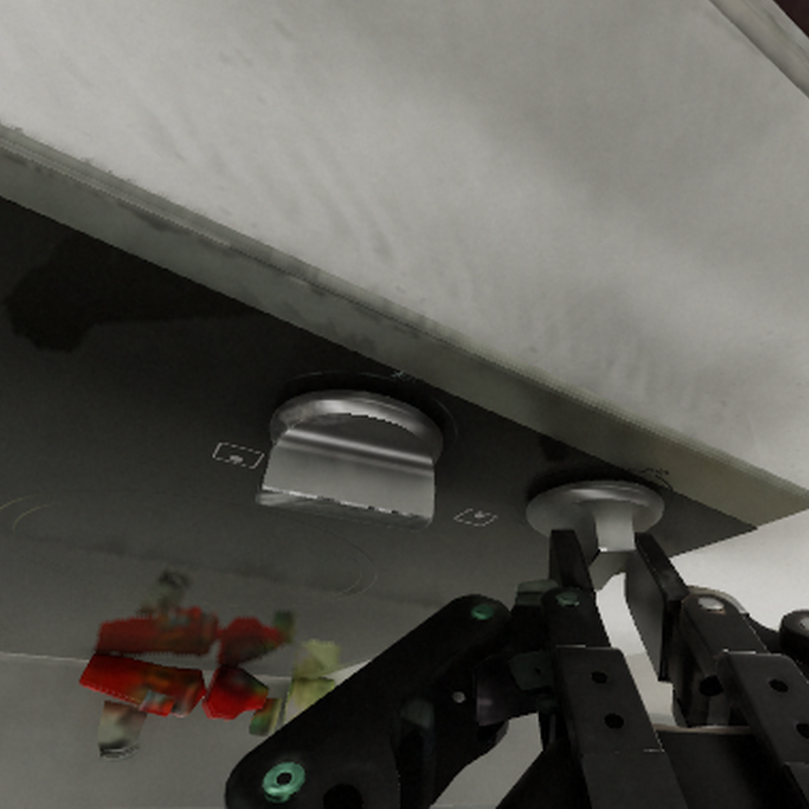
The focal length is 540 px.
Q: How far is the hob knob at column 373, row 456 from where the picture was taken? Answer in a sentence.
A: The camera sees the hob knob at column 373, row 456 at a depth of 12.7 cm.
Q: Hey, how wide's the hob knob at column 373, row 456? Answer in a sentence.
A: The real-world width of the hob knob at column 373, row 456 is close to 3.7 cm.
